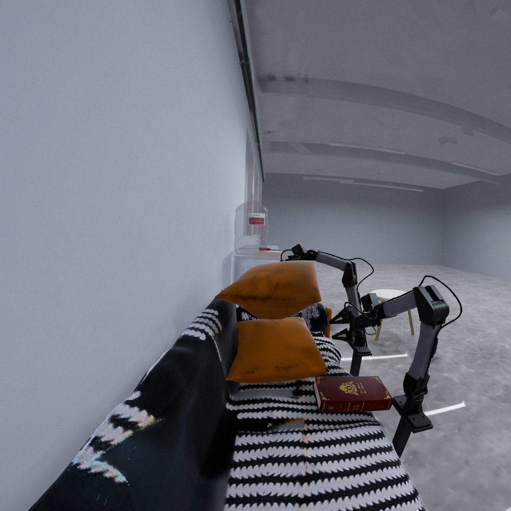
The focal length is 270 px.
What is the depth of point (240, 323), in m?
1.363
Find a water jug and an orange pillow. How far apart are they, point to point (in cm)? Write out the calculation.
Water jug: at (250, 237), depth ≈ 202.3 cm
Orange pillow: at (258, 294), depth ≈ 94.6 cm
Difference in the image plane ≈ 27.8 cm
Depth difference = 202.3 - 94.6 = 107.7 cm
Total distance = √(difference in the image plane² + depth difference²) = √(27.8² + 107.7²) = 111.2 cm
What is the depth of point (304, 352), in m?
1.027
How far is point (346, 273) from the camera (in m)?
1.317
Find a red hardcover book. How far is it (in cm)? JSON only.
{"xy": [334, 398], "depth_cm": 79.7}
